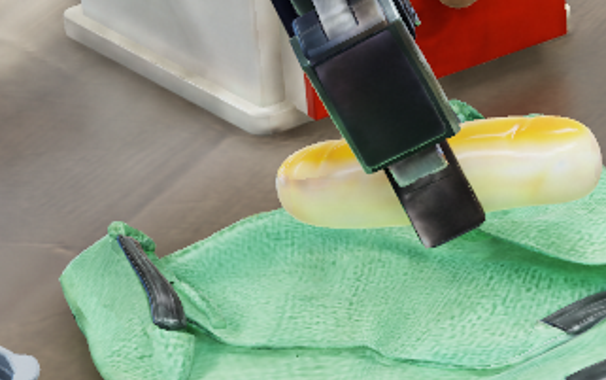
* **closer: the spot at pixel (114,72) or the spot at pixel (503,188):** The spot at pixel (503,188)
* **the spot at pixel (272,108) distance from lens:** 1207 mm
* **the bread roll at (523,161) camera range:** 1017 mm
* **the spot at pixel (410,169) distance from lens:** 993 mm
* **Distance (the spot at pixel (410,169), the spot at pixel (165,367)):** 106 mm
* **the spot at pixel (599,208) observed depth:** 1076 mm
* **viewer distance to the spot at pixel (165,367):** 1033 mm
